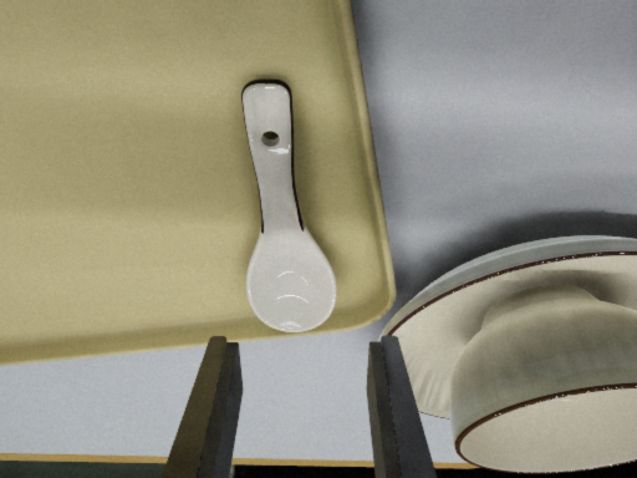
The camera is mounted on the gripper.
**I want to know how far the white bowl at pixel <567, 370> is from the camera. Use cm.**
Around 21.4 centimeters.

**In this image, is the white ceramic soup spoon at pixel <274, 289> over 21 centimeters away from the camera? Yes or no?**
yes

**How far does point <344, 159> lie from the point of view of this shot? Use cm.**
Approximately 20.8 centimeters.

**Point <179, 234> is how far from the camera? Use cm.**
Around 24.4 centimeters.

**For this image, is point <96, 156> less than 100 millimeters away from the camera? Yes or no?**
no

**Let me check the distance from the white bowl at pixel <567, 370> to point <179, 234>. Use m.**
The distance is about 0.174 meters.

